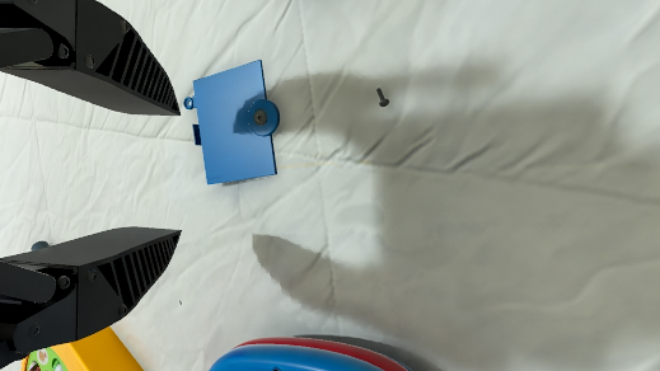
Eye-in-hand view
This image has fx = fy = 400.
From the look of it, the blue battery cover at pixel (237, 122) is 20.1 cm from the camera.
The camera sees pixel (101, 32) at a depth of 12.2 cm.
The depth at pixel (403, 184) is 15.6 cm.
The depth at pixel (257, 236) is 20.6 cm.
The segment joining the blue battery cover at pixel (237, 122) and pixel (277, 234) has a length of 6.0 cm.
The camera sees pixel (550, 47) at a depth of 12.4 cm.
